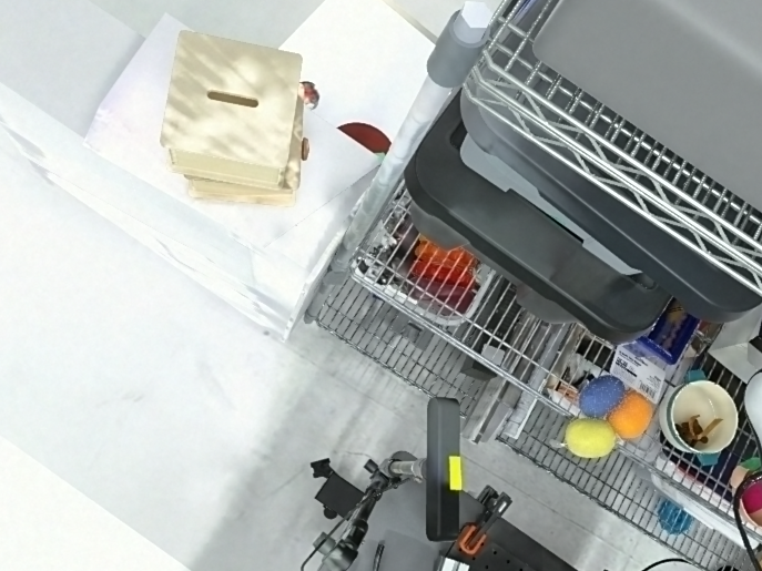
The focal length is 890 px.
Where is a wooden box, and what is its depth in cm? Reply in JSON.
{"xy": [243, 124], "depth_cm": 118.2}
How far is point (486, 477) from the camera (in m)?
2.226
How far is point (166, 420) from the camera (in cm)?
208.4
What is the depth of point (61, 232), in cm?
211.8
